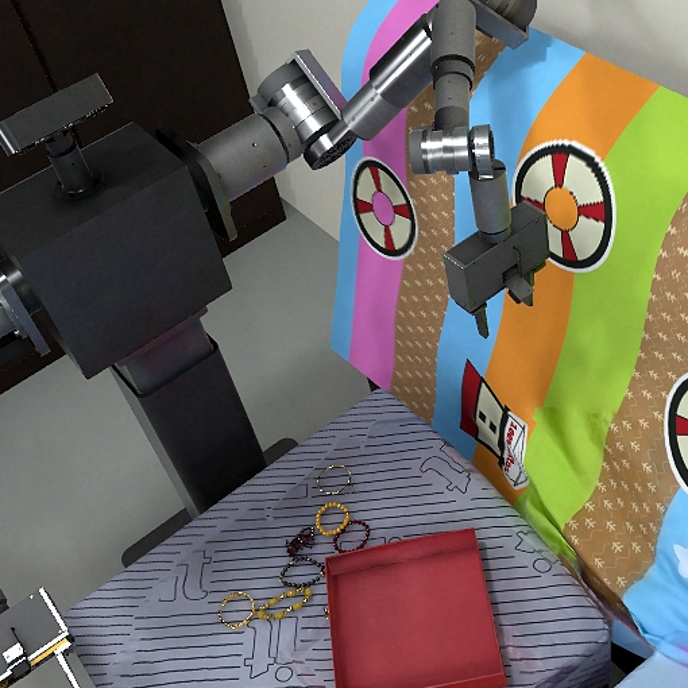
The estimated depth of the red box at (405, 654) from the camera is 1.52m.
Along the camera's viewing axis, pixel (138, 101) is 2.53m out.
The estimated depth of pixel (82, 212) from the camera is 1.41m.
